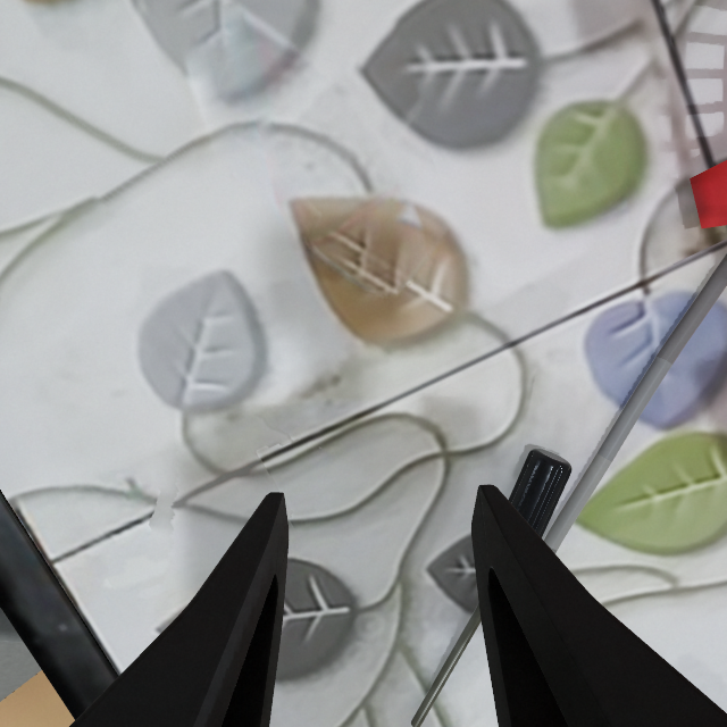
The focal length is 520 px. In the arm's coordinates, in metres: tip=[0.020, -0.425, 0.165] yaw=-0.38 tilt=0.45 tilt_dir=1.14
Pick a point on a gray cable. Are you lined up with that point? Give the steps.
Gray cable: at (635, 411)
Spot straight below the gripper: (368, 421)
Gap right in the picture: about 0.086 m
Gap up in the picture: about 0.004 m
Picture right, in the arm's axes = (cos(yaw), sin(yaw)) = (cos(-0.38), sin(-0.38)) = (0.929, -0.371)
Picture up, in the arm's axes = (-sin(yaw), cos(yaw)) = (0.371, 0.929)
Move = gap right * picture right + gap up * picture up = 0.086 * (0.929, -0.371) + 0.004 * (0.371, 0.929) = (0.081, -0.028) m
Goal = tip + move = (0.020, -0.425) + (0.081, -0.028) = (0.101, -0.453) m
Length of the move = sqrt(0.081^2 + (-0.028)^2) = 0.086 m
Lined up (within 0.02 m)? 0.086 >= 0.02, so no
